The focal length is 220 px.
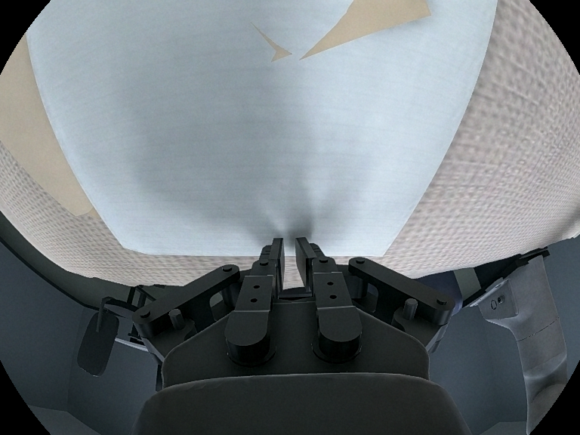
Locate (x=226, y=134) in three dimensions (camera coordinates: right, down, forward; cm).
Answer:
(-2.8, -3.8, 9.3)

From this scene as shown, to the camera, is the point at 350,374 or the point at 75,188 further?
the point at 75,188

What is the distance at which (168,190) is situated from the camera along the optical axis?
0.117 meters

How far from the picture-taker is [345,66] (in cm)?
7.0

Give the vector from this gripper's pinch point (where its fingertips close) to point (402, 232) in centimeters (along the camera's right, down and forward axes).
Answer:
(8.7, -1.4, 0.8)

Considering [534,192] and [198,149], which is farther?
[534,192]

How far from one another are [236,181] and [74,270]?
0.353 m

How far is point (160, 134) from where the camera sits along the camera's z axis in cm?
8.9

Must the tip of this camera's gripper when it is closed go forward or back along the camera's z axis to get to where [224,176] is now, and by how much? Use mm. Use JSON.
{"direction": "back", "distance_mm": 40}

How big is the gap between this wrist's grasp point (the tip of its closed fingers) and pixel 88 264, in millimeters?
278

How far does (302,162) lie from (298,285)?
0.156 metres

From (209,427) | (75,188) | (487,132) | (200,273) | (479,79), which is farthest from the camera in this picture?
(200,273)

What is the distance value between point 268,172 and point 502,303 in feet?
1.723

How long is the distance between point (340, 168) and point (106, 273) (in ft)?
1.030

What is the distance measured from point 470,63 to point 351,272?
11.8 cm

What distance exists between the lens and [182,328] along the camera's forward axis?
7.2 cm

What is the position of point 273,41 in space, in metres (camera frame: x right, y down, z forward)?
(-0.006, -0.063, 0.063)

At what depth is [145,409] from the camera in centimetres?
2.2

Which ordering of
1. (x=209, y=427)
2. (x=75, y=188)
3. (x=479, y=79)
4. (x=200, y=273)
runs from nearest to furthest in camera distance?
(x=209, y=427), (x=479, y=79), (x=75, y=188), (x=200, y=273)

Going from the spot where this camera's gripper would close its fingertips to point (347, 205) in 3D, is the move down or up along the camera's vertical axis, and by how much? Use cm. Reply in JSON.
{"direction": "up", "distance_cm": 3.3}

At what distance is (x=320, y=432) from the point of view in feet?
0.051

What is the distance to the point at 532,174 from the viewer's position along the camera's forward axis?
10.7cm

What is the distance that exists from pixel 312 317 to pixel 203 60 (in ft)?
0.339

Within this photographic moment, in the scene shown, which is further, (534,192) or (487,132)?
(534,192)

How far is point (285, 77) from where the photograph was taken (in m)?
0.074

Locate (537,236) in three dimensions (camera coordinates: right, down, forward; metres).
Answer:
(0.388, 0.029, 0.191)

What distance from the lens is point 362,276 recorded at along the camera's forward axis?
100 mm
